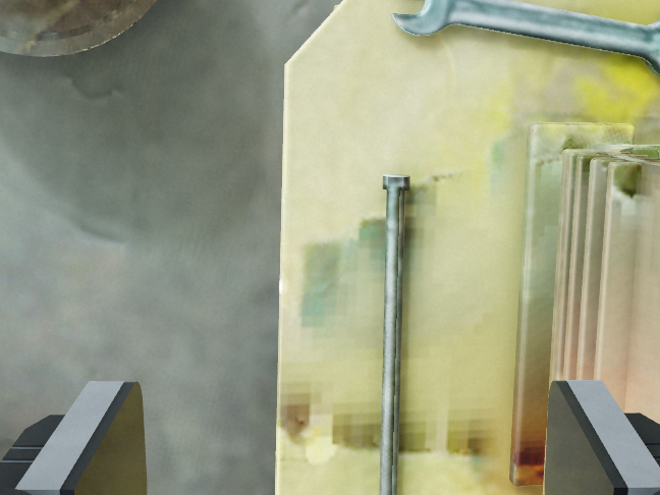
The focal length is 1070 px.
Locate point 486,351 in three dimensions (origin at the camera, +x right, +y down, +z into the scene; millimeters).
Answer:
(50, 33, 341)

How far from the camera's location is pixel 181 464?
0.378 metres

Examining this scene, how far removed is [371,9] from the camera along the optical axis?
1.038 feet

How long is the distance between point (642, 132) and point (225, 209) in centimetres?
14.0

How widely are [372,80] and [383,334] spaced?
7.7cm

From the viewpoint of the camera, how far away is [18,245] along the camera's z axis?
0.355m

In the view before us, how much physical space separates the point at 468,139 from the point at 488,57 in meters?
0.025

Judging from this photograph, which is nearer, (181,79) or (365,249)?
(365,249)

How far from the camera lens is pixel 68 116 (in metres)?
0.352

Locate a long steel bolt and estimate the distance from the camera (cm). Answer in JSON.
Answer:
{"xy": [393, 233], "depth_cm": 32.2}

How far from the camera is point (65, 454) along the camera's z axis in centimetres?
12.8

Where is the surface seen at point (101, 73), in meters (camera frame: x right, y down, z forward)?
(-0.074, -0.056, 0.352)

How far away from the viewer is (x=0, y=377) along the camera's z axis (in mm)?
361

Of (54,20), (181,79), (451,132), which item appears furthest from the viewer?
(181,79)

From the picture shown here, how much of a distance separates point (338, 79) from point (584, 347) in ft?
0.352

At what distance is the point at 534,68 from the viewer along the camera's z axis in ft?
1.082

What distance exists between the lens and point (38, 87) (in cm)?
34.9

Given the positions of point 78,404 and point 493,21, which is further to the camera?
point 493,21
